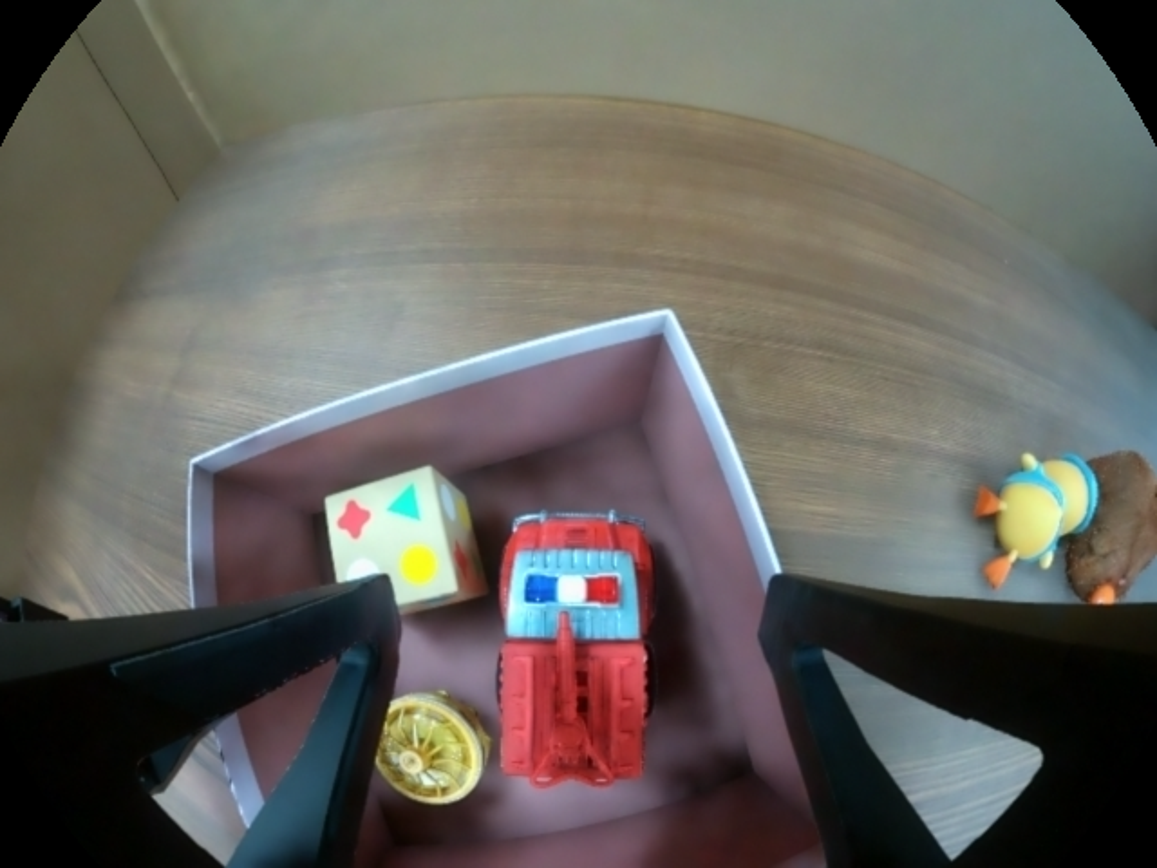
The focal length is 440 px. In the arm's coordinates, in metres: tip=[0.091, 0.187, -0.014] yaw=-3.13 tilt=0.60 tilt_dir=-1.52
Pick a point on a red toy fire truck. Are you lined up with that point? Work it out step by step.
Red toy fire truck: pixel (577, 715)
Spot straight below the gripper: (590, 610)
Offset right in the image ≈ -0.004 m
Offset up in the image ≈ -0.033 m
Image right, in the arm's axes = (cos(yaw), sin(yaw)) = (cos(-3.13), sin(-3.13)) = (-1.000, -0.012)
Image up, in the arm's axes = (-sin(yaw), cos(yaw)) = (0.012, -1.000)
Move = offset right · image right + offset up · image up = -0.004 · (-1.000, -0.012) + (-0.033) · (0.012, -1.000) = (0.004, 0.033) m
Goal = tip + move = (0.091, 0.187) + (0.004, 0.033) = (0.095, 0.220) m
Length of the move = √(0.004² + 0.033²) = 0.033 m
Lined up (within 0.02 m)? 0.033 ≥ 0.02, so no
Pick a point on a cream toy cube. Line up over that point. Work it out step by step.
Cream toy cube: pixel (436, 528)
Spot straight below the gripper: (590, 610)
Offset right in the image ≈ -0.056 m
Offset up in the image ≈ 0.028 m
Image right, in the arm's axes = (cos(yaw), sin(yaw)) = (cos(-3.13), sin(-3.13)) = (-1.000, -0.012)
Image up, in the arm's axes = (-sin(yaw), cos(yaw)) = (0.012, -1.000)
Move = offset right · image right + offset up · image up = -0.056 · (-1.000, -0.012) + 0.028 · (0.012, -1.000) = (0.056, -0.027) m
Goal = tip + move = (0.091, 0.187) + (0.056, -0.027) = (0.147, 0.160) m
Length of the move = √(0.056² + (-0.027)²) = 0.062 m
Lined up before the move (within 0.02 m)? 0.062 ≥ 0.02, so no
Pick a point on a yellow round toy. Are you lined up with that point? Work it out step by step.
Yellow round toy: pixel (420, 762)
Spot straight below the gripper: (590, 610)
Offset right in the image ≈ -0.067 m
Offset up in the image ≈ -0.067 m
Image right, in the arm's axes = (cos(yaw), sin(yaw)) = (cos(-3.13), sin(-3.13)) = (-1.000, -0.012)
Image up, in the arm's axes = (-sin(yaw), cos(yaw)) = (0.012, -1.000)
Move = offset right · image right + offset up · image up = -0.067 · (-1.000, -0.012) + (-0.067) · (0.012, -1.000) = (0.066, 0.068) m
Goal = tip + move = (0.091, 0.187) + (0.066, 0.068) = (0.157, 0.255) m
Length of the move = √(0.066² + 0.068²) = 0.095 m
Lined up (within 0.02 m)? 0.095 ≥ 0.02, so no
